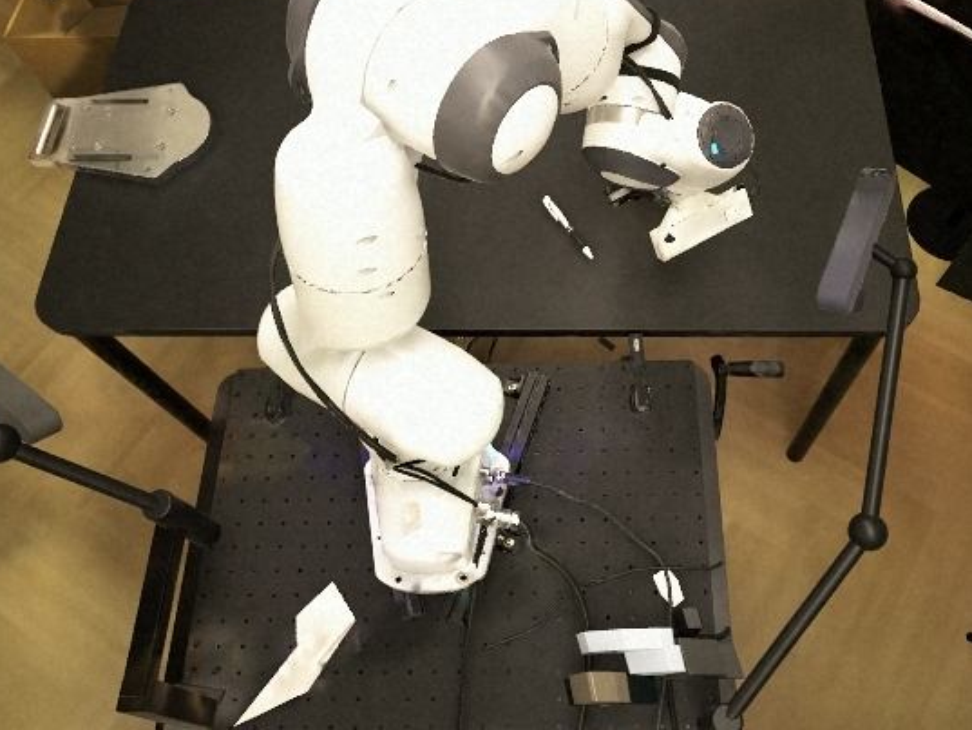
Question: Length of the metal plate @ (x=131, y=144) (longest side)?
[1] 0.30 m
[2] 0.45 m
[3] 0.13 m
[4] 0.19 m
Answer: 1

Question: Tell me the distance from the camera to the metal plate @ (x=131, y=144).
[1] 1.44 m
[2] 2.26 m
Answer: 1

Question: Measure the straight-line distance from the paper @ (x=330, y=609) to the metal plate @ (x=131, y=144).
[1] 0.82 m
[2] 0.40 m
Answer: 1

